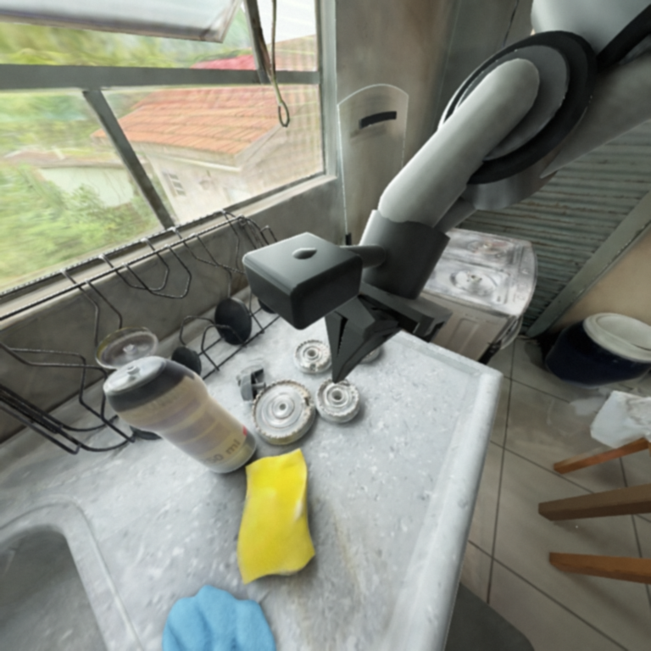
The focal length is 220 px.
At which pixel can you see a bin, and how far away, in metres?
(598, 352), 1.090 metres

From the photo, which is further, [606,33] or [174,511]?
[174,511]

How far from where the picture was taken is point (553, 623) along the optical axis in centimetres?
72.6

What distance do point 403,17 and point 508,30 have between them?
1.930ft

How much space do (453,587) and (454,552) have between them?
2.5 cm

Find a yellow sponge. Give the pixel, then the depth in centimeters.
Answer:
(281, 504), 24.0 centimeters

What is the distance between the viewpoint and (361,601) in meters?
0.21

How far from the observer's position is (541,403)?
122.4 centimetres

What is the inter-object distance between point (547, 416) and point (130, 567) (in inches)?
66.59

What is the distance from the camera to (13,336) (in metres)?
0.29

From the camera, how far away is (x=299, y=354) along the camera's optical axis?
0.40 m

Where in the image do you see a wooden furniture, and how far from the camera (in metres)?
(622, 566), 0.606 metres

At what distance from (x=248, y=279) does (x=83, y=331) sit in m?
0.41

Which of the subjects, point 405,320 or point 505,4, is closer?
point 405,320

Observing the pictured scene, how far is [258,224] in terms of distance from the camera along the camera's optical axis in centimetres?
51.6

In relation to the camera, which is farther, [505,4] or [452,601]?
[505,4]

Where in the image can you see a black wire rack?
(71, 287)

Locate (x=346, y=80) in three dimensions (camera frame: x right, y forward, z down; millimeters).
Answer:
(52, 555, -619)

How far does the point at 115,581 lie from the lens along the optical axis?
22.9cm

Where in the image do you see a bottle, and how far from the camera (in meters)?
[183,423], 0.190 meters

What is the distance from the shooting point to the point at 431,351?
39.8 cm

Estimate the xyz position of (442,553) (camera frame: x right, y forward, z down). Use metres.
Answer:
(0.118, 0.222, 0.230)
